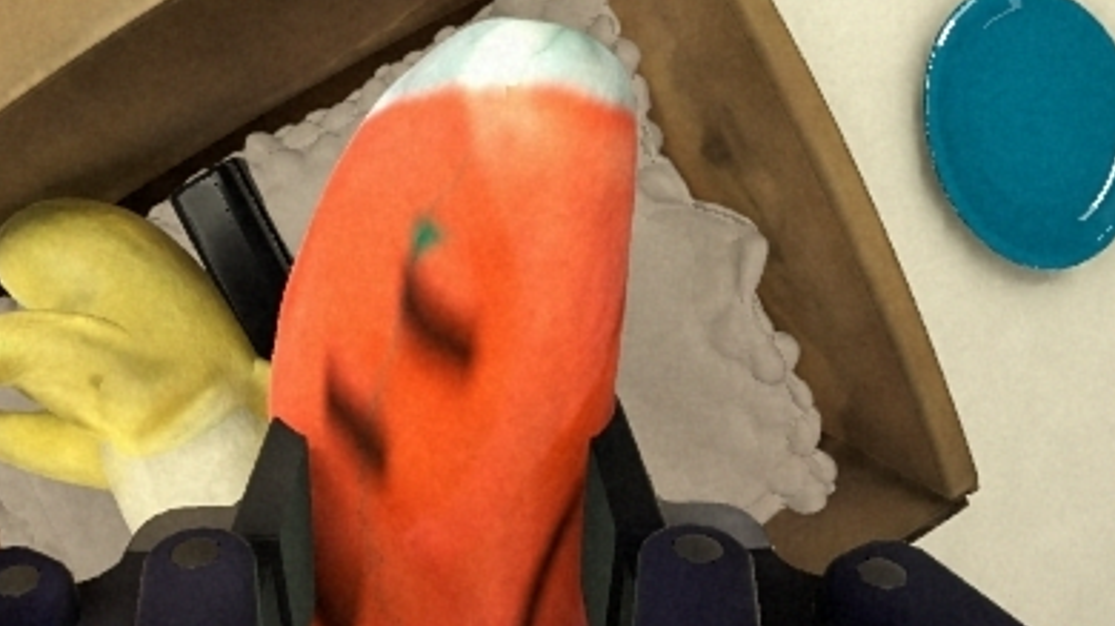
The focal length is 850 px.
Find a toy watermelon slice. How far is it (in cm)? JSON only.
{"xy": [441, 255], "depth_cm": 9.5}
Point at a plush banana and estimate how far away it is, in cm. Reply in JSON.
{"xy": [144, 401], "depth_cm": 18.2}
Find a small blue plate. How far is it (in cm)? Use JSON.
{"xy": [1042, 132], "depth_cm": 24.0}
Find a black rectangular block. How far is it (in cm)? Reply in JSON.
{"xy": [230, 195], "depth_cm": 20.4}
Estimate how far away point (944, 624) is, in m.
0.067
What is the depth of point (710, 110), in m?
0.179
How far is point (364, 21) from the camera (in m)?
0.207
